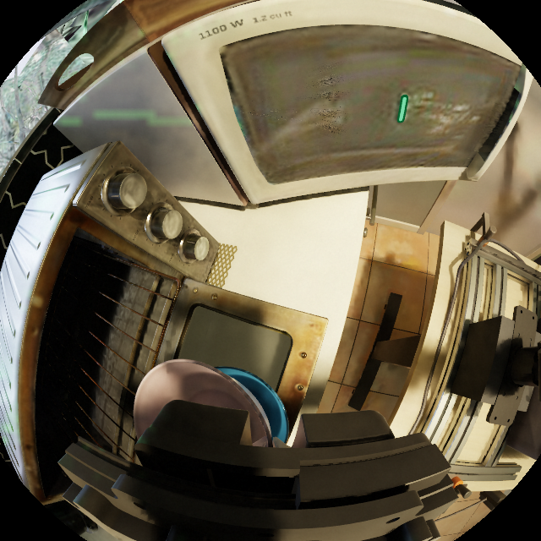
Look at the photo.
Q1. the depth at pixel <374, 324>? Use cm.
A1. Approximately 110.4 cm.

Q2. Which object, pixel <346, 70> or pixel <412, 347>, has more distance to the camera?
A2. Pixel <412, 347>.

Q3. What distance separates pixel <346, 70> from pixel <374, 324>? Use cm.
A3. Approximately 117.8 cm.

Q4. Pixel <177, 91> or pixel <351, 340>, farther from camera?
A4. Pixel <351, 340>.

Q5. closer one? pixel <301, 58> / pixel <395, 211>
A5. Pixel <301, 58>.

Q6. What distance is there between pixel <301, 58> and pixel <177, 91>? Use cm.
A6. Approximately 12.4 cm.

